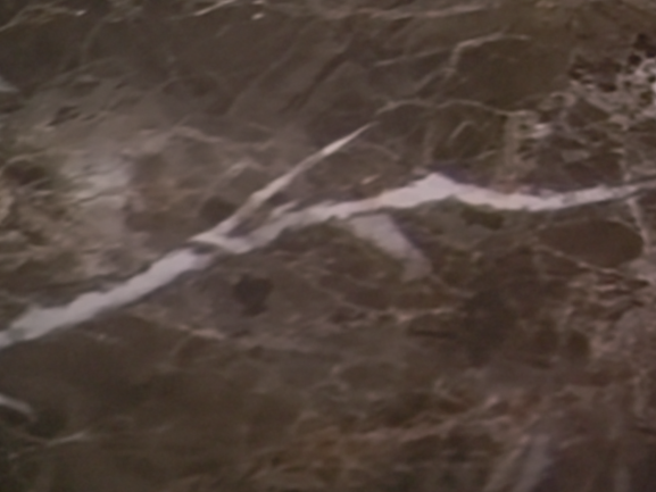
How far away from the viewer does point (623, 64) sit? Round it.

0.24 metres

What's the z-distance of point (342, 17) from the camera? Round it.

0.25 metres

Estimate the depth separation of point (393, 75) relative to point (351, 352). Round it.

0.04 metres

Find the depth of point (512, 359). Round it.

0.20 metres

